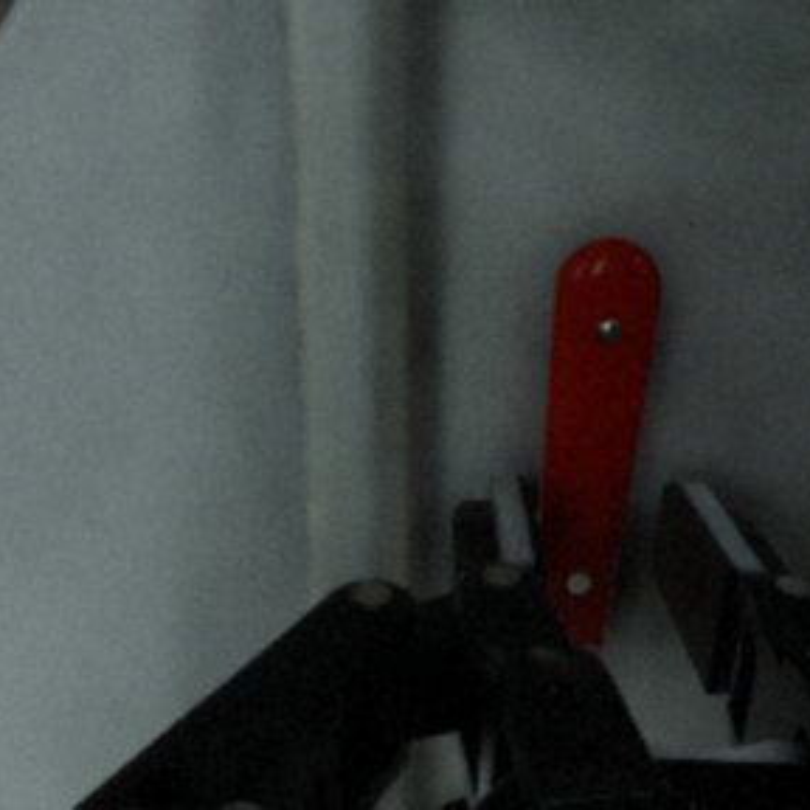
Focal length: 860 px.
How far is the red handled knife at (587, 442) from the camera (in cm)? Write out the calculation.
Physical span ≈ 1.7 cm
Endpoints: (542, 437), (634, 448)
Span in pixels = √((634 - 542)² + (448 - 437)²) = 93 px
Depth = focal length · physical span / span in pixels = 860 · 1.7 / 93 = 15.7 cm
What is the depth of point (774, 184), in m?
0.15
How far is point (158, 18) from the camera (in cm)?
15.0
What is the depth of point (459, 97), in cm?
14.9
